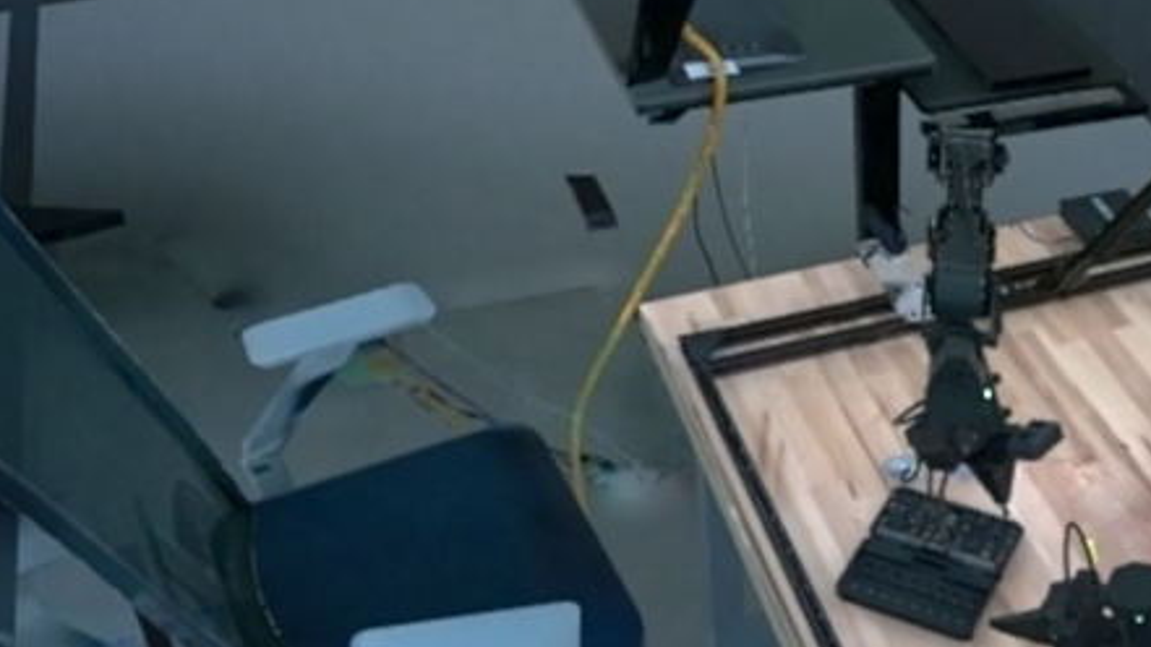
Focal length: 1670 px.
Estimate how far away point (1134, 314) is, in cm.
224.9
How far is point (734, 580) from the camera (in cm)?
251.1
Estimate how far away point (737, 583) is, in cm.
251.6
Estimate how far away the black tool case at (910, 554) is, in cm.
190.4
